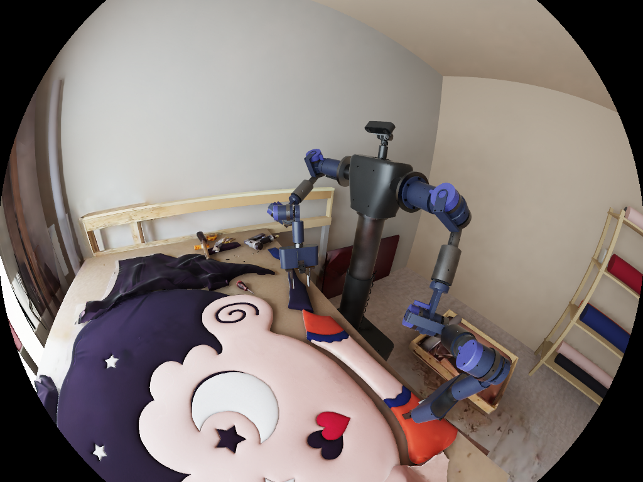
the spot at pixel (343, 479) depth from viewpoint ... 12 inches
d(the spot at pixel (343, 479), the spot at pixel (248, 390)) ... 14 inches
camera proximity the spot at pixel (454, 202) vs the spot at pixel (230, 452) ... the spot at pixel (230, 452)
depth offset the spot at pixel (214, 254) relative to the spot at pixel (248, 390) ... 27 inches
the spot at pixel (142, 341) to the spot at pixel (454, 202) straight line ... 45 inches
